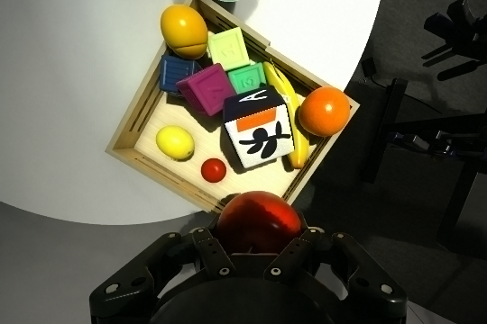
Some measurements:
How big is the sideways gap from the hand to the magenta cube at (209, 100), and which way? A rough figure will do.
Should be 3 inches left.

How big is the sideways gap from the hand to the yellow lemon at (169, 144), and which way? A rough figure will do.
Should be 6 inches left.

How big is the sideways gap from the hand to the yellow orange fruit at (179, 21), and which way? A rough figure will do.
Should be 4 inches left.

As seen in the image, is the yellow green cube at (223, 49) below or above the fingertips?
In the image, the yellow green cube at (223, 49) is above the fingertips.

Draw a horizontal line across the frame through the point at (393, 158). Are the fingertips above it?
No.

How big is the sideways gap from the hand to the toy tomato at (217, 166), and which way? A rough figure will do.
Should be 3 inches left.

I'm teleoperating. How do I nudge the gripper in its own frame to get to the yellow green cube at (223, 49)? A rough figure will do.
Go 2 inches left, 9 inches up and 4 inches forward.

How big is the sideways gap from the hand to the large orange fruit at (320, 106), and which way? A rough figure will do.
Should be 3 inches right.

